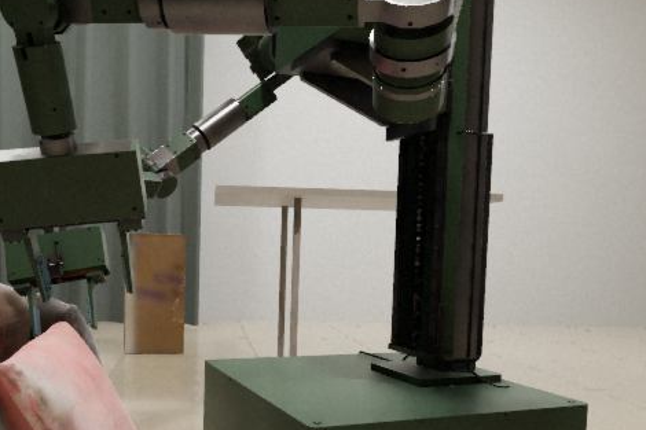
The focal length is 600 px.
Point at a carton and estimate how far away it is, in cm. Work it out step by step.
Pixel: (162, 296)
Opposite edges: (154, 233), (154, 354)
Apparent span = 354 - 233 = 121 px
Actual span ≈ 54.6 cm
Distance = focal length × actual span / apparent span = 600 × 54.6 / 121 = 270.7 cm
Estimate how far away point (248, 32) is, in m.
0.502
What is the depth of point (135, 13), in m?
0.522
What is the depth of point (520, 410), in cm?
92.5
